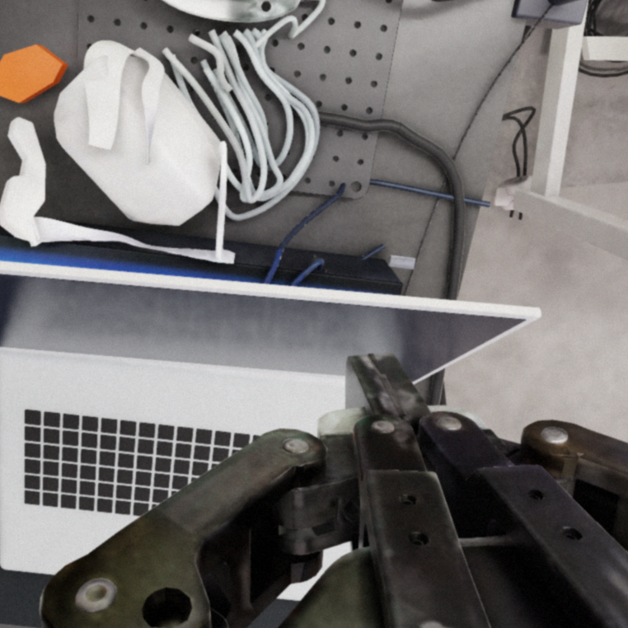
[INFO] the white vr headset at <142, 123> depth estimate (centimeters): 53.4
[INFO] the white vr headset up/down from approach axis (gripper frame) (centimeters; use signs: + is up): 5.7
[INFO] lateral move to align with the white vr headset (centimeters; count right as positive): -11.4
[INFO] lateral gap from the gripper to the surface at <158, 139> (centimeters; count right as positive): -10.1
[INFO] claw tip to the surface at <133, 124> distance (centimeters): 42.6
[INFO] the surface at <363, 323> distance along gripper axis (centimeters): 21.7
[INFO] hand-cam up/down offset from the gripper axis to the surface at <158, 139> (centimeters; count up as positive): 4.3
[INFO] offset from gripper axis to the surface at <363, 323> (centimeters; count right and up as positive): 4.6, -5.9
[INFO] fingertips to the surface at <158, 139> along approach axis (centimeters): 40.6
